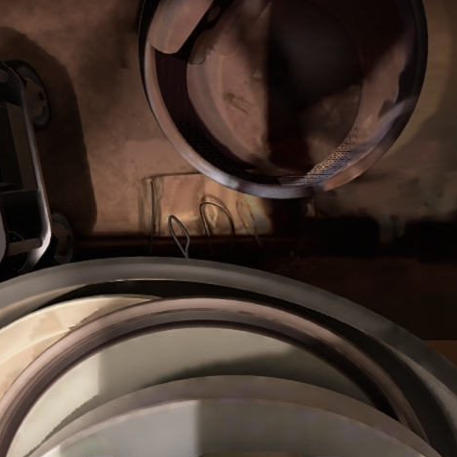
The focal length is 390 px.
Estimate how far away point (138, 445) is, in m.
0.09
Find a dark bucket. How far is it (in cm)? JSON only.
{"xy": [270, 63], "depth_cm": 95.5}
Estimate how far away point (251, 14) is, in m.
0.94
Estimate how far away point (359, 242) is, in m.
1.02
